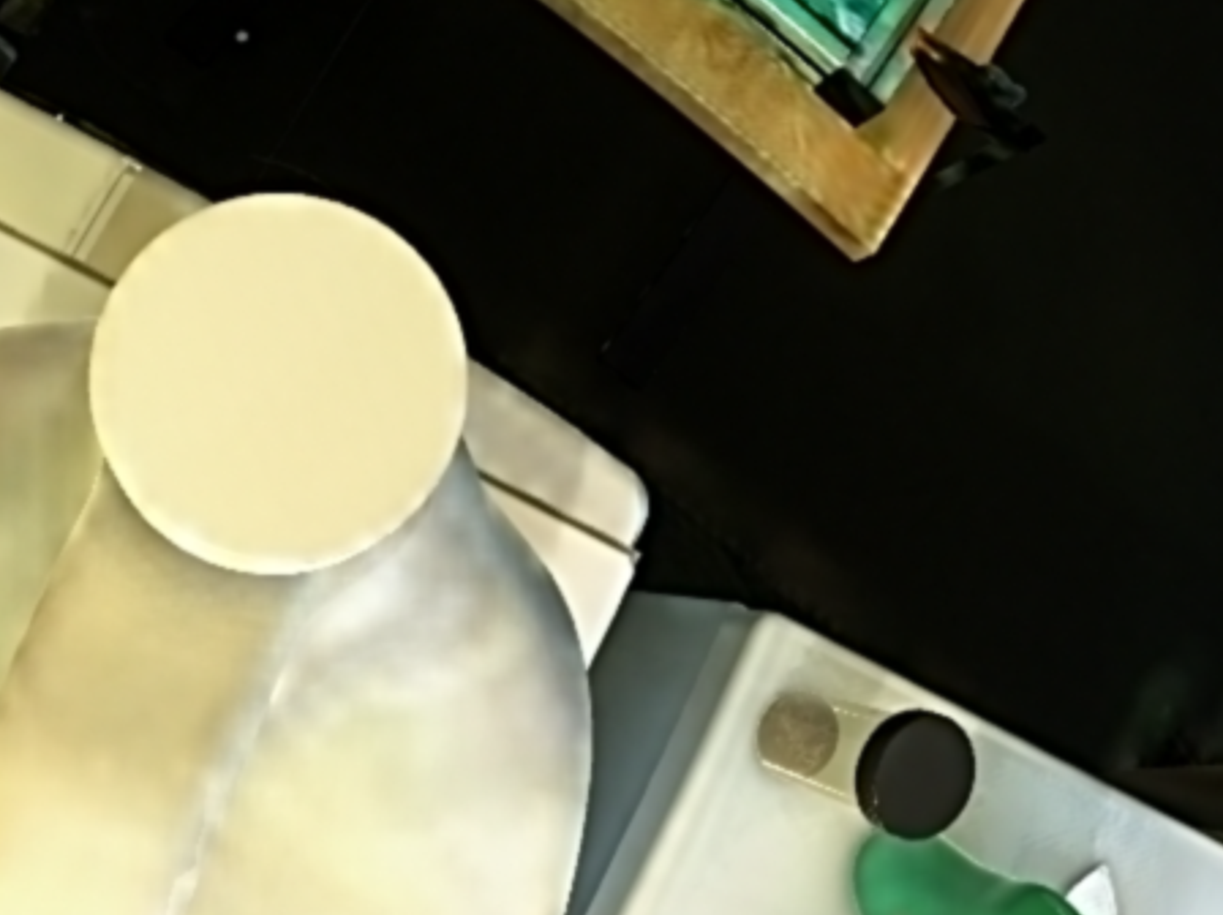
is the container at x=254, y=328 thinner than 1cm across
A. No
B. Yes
A
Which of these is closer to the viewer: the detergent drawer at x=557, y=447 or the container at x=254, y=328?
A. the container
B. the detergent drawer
A
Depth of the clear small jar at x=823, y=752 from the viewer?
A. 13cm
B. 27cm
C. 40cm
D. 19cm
C
